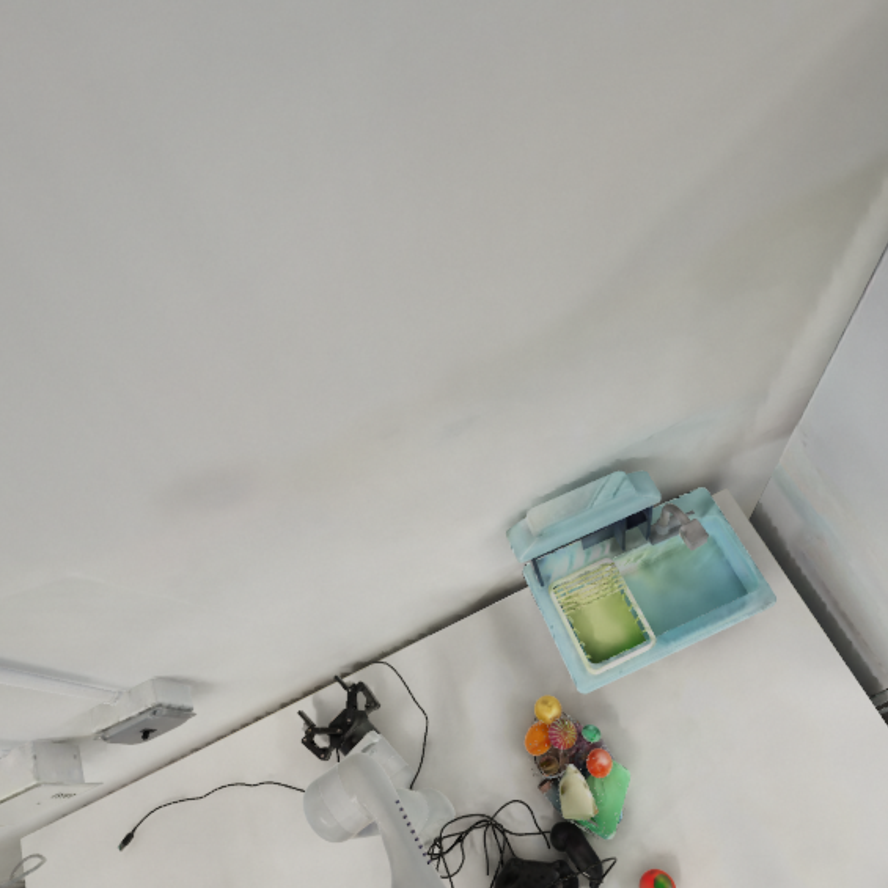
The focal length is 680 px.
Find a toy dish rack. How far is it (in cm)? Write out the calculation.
Location: (609, 612)
Edge pixels: (580, 570), (625, 661)
Size in the image = √((625 - 580)² + (661 - 570)²) = 102 px
Actual size ≈ 18.5 cm
Distance from the camera = focal length × actual size / size in the image = 680 × 18.5 / 102 = 123.3 cm
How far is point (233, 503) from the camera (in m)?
0.75
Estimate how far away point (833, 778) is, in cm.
118.5
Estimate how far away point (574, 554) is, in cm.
129.3
